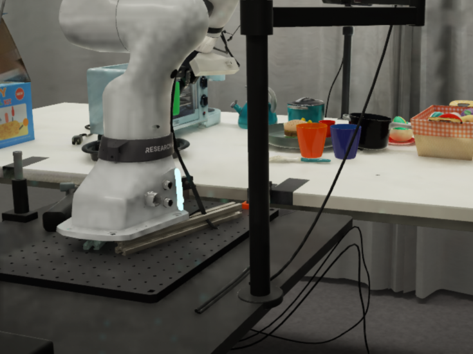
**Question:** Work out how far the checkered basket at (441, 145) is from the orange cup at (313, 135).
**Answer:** It comes to 0.32 meters.

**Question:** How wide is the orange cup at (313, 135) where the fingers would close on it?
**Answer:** About 0.07 meters, judging by the image.

